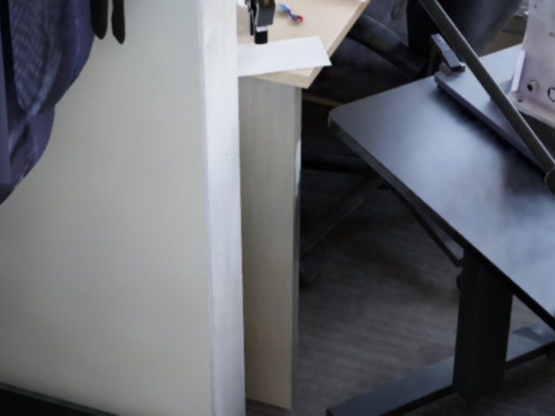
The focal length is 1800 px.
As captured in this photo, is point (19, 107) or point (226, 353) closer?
point (19, 107)

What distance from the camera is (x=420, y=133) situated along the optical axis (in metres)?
2.789

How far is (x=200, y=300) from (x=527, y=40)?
26.66 inches

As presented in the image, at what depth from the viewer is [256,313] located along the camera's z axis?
10.662ft

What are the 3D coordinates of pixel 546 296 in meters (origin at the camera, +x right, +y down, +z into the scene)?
(0.369, 0.122, 2.471)

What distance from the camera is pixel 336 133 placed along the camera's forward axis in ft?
9.233

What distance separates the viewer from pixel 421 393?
3279mm

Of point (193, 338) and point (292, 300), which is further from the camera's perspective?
point (292, 300)

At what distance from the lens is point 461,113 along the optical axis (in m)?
2.833

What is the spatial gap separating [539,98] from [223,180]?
51.2 centimetres

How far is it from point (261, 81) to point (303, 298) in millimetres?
772

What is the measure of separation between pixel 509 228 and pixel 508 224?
10 millimetres

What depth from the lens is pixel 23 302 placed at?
309.9 centimetres

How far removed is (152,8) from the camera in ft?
8.658

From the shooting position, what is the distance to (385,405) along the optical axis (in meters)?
3.254

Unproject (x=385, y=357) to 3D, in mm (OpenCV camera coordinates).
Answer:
(208, 288, 3474)

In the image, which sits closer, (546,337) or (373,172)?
(546,337)
